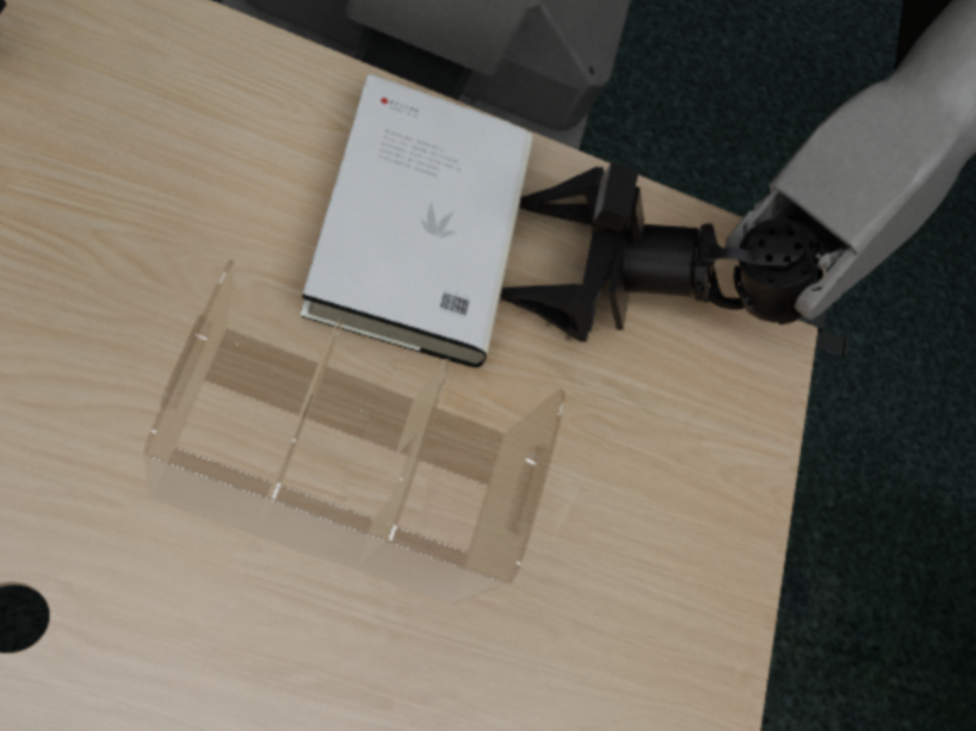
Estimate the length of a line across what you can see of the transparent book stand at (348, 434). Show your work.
Actual size ≈ 24.7 cm
Opposite edges: (171, 373), (540, 501)
Size in the image = sqrt((540 - 171)^2 + (501 - 373)^2) = 391 px
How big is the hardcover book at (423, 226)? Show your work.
Actual size ≈ 21.3 cm
Opposite edges: (389, 343), (459, 105)
Size in the image = sqrt((459 - 389)^2 + (343 - 105)^2) = 248 px
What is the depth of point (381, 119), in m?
0.884
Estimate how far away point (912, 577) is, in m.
1.672
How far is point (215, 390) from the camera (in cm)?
80.6
